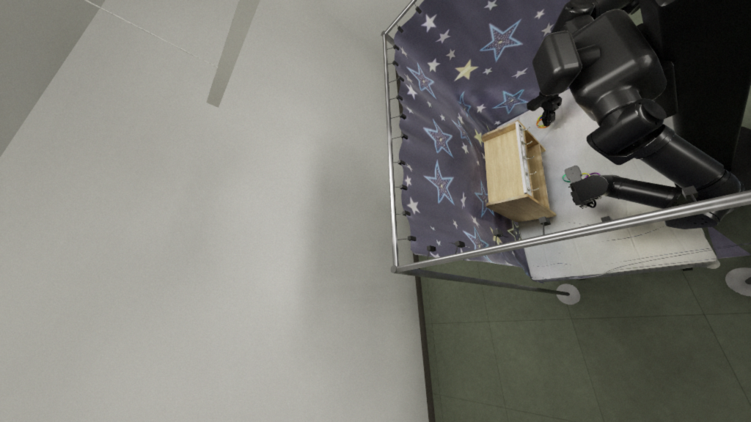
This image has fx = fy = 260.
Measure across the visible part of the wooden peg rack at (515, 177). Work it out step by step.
Physical size ≈ 52.4 cm
Opposite edges: (507, 124), (523, 221)
Apparent size = √((523 - 507)² + (221 - 124)²) = 98 px
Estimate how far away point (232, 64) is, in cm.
65.8
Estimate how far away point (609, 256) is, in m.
1.151
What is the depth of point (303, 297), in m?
1.923
